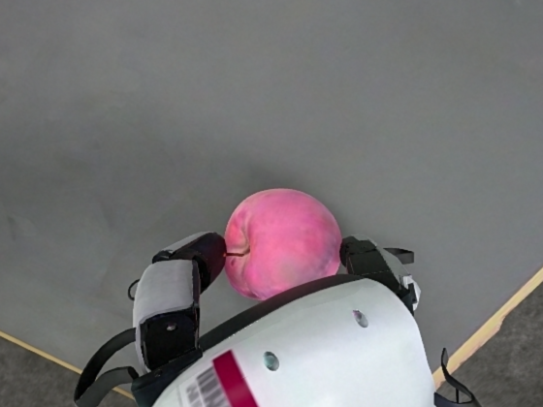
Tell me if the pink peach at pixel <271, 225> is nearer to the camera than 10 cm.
No
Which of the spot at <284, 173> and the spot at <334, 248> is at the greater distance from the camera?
spot at <284, 173>
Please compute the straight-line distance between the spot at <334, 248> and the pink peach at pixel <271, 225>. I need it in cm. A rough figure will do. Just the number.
4
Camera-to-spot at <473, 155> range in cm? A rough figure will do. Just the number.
24
